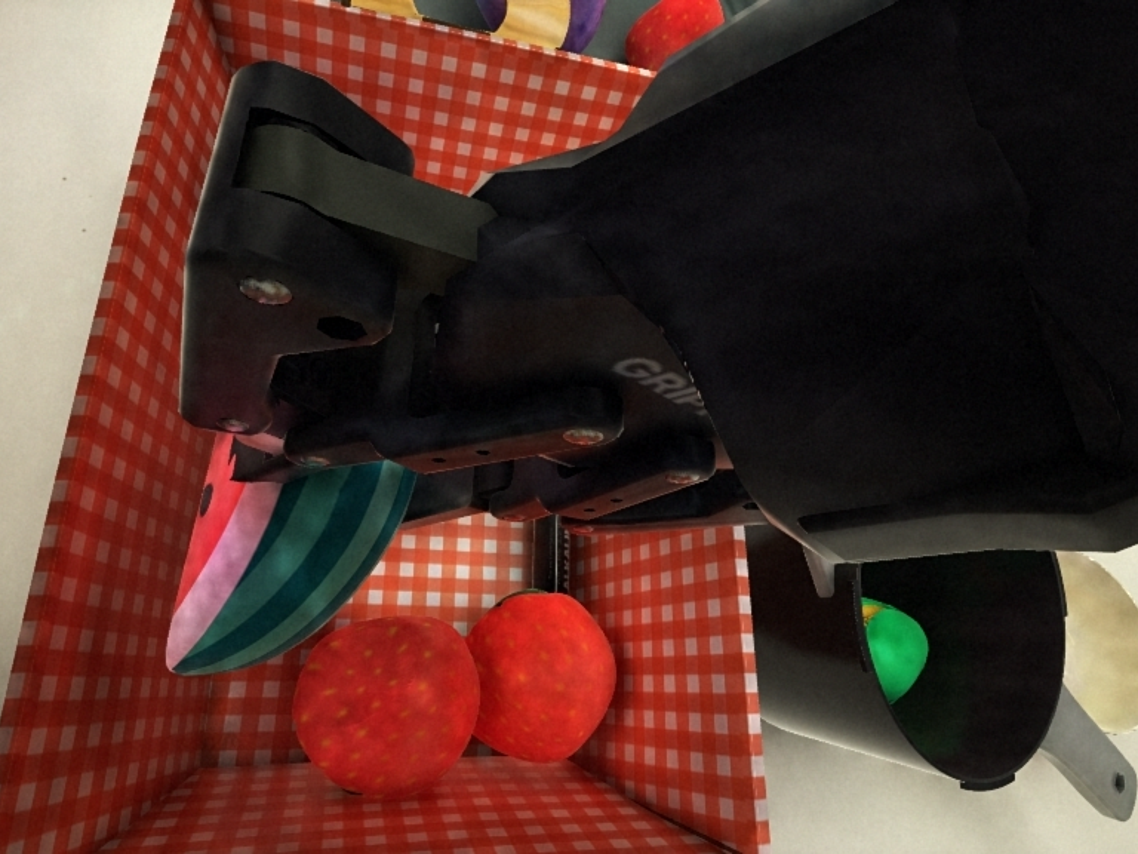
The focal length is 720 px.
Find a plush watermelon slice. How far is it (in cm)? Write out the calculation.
Position in the image: (263, 605)
Edges: (189, 544), (361, 586)
Span in pixels = √((361 − 189)² + (586 − 544)²) = 177 px
Physical span ≈ 4.0 cm
Distance from the camera = focal length × physical span ÷ span in pixels = 720 × 4.0 ÷ 177 = 16.3 cm
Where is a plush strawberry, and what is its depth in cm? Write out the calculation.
Position in the image: (400, 706)
Edges: (292, 707), (478, 707)
Span in pixels = 478 − 292 = 186 px
Physical span ≈ 5.3 cm
Distance from the camera = focal length × physical span ÷ span in pixels = 720 × 5.3 ÷ 186 = 20.5 cm
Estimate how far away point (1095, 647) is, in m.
0.335
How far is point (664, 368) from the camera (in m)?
0.099
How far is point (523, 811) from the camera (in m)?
0.209
